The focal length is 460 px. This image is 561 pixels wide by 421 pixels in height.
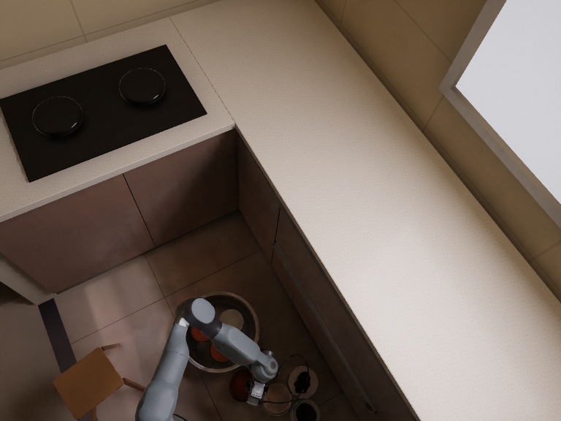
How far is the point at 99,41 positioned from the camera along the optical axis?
186.9 cm

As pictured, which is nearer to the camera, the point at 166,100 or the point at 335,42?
the point at 166,100

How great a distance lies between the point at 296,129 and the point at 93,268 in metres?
1.176

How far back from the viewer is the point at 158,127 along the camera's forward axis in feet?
5.554

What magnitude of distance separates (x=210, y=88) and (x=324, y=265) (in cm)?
82.9

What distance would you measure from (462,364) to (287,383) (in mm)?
910

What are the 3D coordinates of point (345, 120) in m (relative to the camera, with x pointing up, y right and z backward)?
(0.348, 0.252, -1.780)

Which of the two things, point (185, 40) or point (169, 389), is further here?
point (185, 40)

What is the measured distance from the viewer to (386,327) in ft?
4.698

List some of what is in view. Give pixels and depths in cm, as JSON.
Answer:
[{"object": "drawer", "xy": [350, 387], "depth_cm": 191.5}, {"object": "wooden stool", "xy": [83, 392], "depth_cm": 179.5}, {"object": "brown cabinet door", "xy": [199, 182], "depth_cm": 200.8}]

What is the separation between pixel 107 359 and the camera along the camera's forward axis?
1854 mm

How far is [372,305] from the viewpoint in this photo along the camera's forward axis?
145.9 cm

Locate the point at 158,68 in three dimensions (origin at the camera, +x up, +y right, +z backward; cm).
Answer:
(55.9, -47.9, -181.8)

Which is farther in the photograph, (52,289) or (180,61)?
(52,289)

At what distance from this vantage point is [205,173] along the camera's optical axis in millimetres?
1976

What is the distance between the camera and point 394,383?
137.8 centimetres

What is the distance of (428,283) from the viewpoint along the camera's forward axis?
1507 millimetres

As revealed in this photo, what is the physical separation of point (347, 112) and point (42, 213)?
1183 mm
